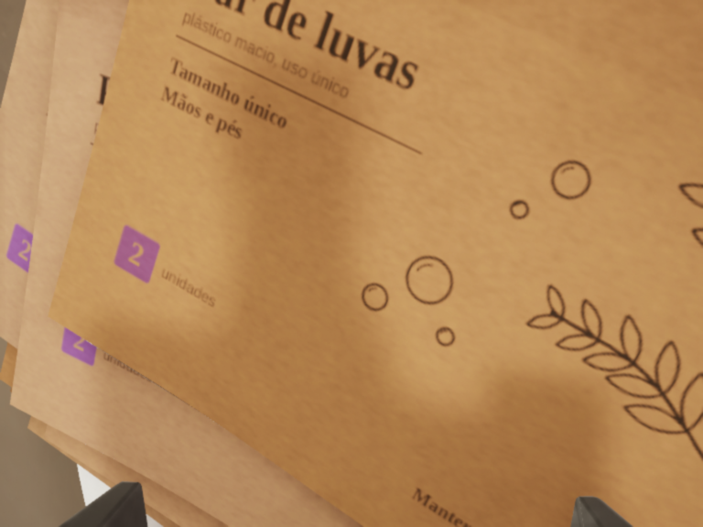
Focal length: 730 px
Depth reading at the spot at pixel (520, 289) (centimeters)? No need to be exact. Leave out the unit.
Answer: 14
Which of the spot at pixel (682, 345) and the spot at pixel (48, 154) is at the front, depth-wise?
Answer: spot at pixel (682, 345)
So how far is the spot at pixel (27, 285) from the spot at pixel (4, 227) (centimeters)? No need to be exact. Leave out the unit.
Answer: 2
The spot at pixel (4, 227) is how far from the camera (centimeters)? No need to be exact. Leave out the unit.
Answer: 20
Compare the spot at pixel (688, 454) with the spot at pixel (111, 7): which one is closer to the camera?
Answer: spot at pixel (688, 454)
